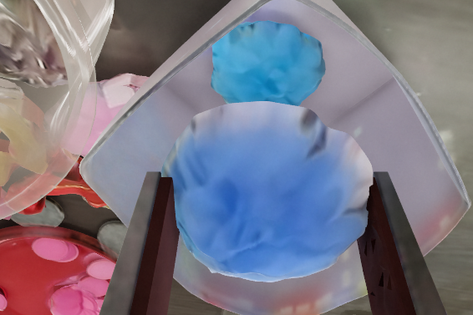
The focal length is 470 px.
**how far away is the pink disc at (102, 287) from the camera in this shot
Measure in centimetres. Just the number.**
27.8

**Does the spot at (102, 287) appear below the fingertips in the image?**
yes

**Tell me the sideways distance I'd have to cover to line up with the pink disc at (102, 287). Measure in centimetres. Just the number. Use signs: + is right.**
-9.2

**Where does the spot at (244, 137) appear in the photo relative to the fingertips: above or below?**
above

